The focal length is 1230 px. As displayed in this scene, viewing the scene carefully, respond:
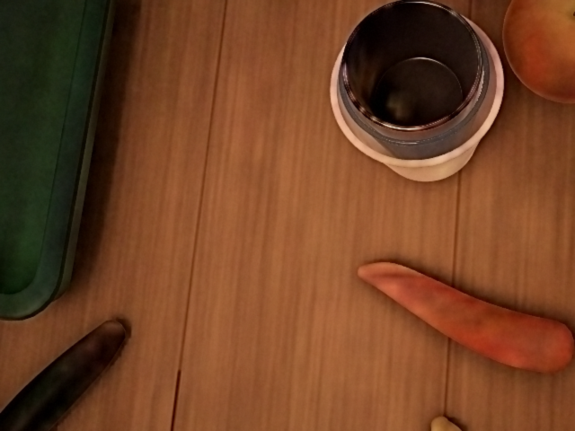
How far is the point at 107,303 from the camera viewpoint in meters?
0.752

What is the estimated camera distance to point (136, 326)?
0.745 m

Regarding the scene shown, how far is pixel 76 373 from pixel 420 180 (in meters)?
0.232

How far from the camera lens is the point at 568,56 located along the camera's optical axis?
0.671 meters

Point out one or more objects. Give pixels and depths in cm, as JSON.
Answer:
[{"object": "orange carrot", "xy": [437, 301], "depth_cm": 68.9}]

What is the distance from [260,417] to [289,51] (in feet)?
0.750

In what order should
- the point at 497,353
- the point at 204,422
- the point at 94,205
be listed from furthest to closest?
the point at 94,205 → the point at 204,422 → the point at 497,353

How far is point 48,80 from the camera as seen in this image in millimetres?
796

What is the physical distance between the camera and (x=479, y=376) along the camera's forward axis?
69.8 centimetres

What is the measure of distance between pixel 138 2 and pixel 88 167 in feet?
0.386

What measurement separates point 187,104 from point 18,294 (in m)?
0.165

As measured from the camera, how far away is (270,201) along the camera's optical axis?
75.0 centimetres

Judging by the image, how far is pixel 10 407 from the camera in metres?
0.723

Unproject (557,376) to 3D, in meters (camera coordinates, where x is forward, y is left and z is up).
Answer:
(0.690, -0.151, -0.090)

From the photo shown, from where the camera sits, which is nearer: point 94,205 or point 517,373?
point 517,373

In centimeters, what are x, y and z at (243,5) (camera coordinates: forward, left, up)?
(79.0, 2.8, 13.4)

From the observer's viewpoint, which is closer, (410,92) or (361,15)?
(410,92)

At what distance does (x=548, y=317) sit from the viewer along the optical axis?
0.700 meters
